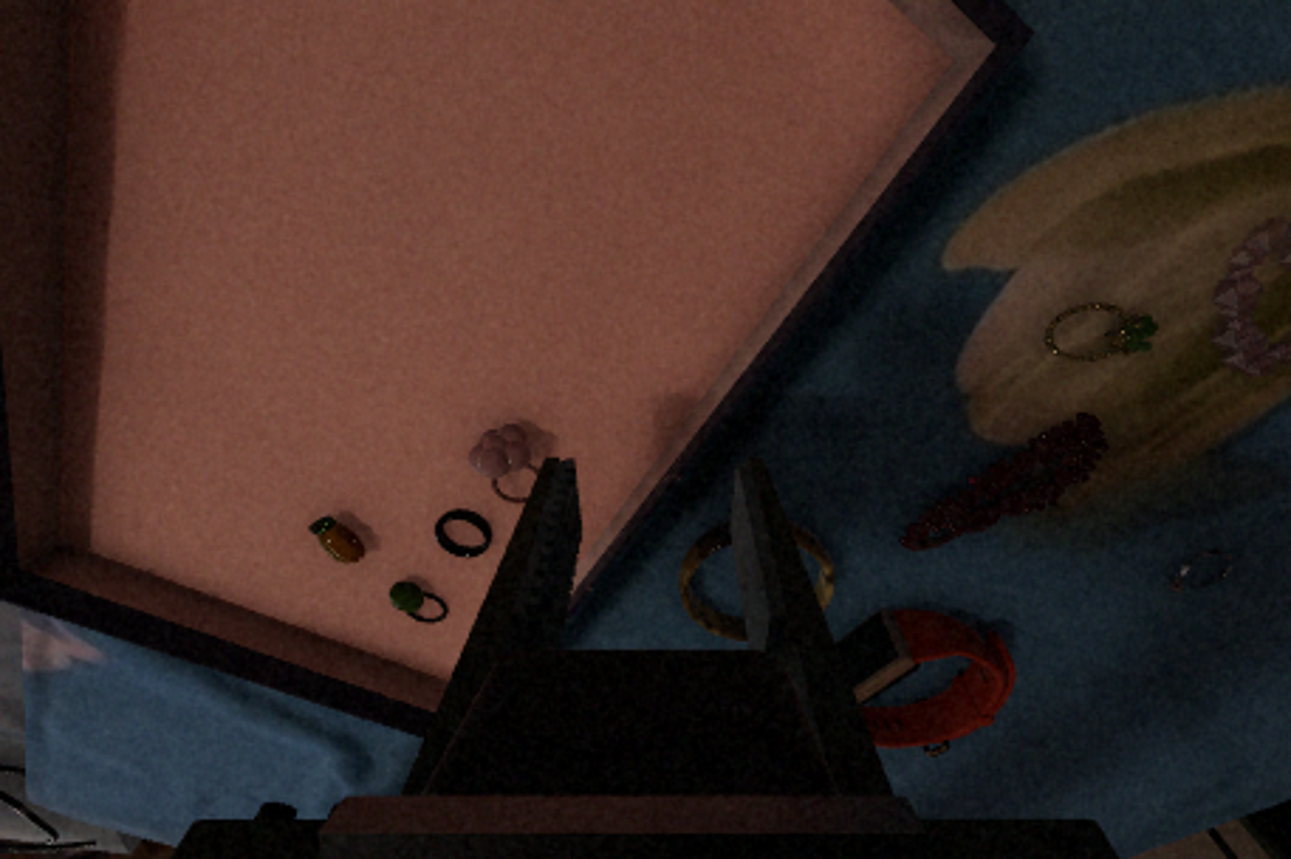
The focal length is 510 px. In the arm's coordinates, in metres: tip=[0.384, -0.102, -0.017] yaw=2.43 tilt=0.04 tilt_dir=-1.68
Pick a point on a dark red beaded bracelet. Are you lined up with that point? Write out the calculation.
Dark red beaded bracelet: at (942, 518)
Spot straight below the gripper: (659, 411)
Error right in the image ≈ 0.105 m
Error up in the image ≈ -0.041 m
Image right, in the arm's axes = (cos(yaw), sin(yaw)) = (cos(2.43), sin(2.43)) = (-0.757, 0.653)
Image up, in the arm's axes = (-sin(yaw), cos(yaw)) = (-0.653, -0.757)
Move = error right × image right + error up × image up = 0.105 × (-0.757, 0.653) + (-0.041) × (-0.653, -0.757) = (-0.053, 0.100) m
New position = tip + move = (0.384, -0.102) + (-0.053, 0.100) = (0.331, -0.002) m
Length of the move = √((-0.053)² + 0.100²) = 0.113 m
Lined up (within 0.02 m)? 0.113 ≥ 0.02, so no
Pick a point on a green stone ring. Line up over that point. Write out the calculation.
Green stone ring: at (1142, 329)
Spot straight below the gripper: (659, 411)
Error right in the image ≈ 0.143 m
Error up in the image ≈ 0.031 m
Image right, in the arm's axes = (cos(yaw), sin(yaw)) = (cos(2.43), sin(2.43)) = (-0.757, 0.653)
Image up, in the arm's axes = (-sin(yaw), cos(yaw)) = (-0.653, -0.757)
Move = error right × image right + error up × image up = 0.143 × (-0.757, 0.653) + 0.031 × (-0.653, -0.757) = (-0.128, 0.070) m
New position = tip + move = (0.384, -0.102) + (-0.128, 0.070) = (0.256, -0.032) m
Length of the move = √((-0.128)² + 0.070²) = 0.146 m
Lined up to begin with (within 0.02 m)? 0.146 ≥ 0.02, so no
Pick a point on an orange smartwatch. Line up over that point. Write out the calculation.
Orange smartwatch: at (863, 659)
Spot straight below the gripper: (659, 411)
Error right in the image ≈ 0.086 m
Error up in the image ≈ -0.107 m
Image right, in the arm's axes = (cos(yaw), sin(yaw)) = (cos(2.43), sin(2.43)) = (-0.757, 0.653)
Image up, in the arm's axes = (-sin(yaw), cos(yaw)) = (-0.653, -0.757)
Move = error right × image right + error up × image up = 0.086 × (-0.757, 0.653) + (-0.107) × (-0.653, -0.757) = (0.005, 0.137) m
New position = tip + move = (0.384, -0.102) + (0.005, 0.137) = (0.389, 0.035) m
Length of the move = √(0.005² + 0.137²) = 0.137 m
Lined up to begin with (within 0.02 m)? 0.137 ≥ 0.02, so no
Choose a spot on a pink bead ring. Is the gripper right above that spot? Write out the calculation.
Pink bead ring: at (501, 447)
Spot straight below the gripper: (659, 411)
Error right in the image ≈ -0.051 m
Error up in the image ≈ -0.007 m
Image right, in the arm's axes = (cos(yaw), sin(yaw)) = (cos(2.43), sin(2.43)) = (-0.757, 0.653)
Image up, in the arm's axes = (-sin(yaw), cos(yaw)) = (-0.653, -0.757)
Move = error right × image right + error up × image up = -0.051 × (-0.757, 0.653) + (-0.007) × (-0.653, -0.757) = (0.043, -0.028) m
New position = tip + move = (0.384, -0.102) + (0.043, -0.028) = (0.427, -0.130) m
Length of the move = √(0.043² + (-0.028)²) = 0.051 m
Lined up (within 0.02 m)? 0.051 ≥ 0.02, so no
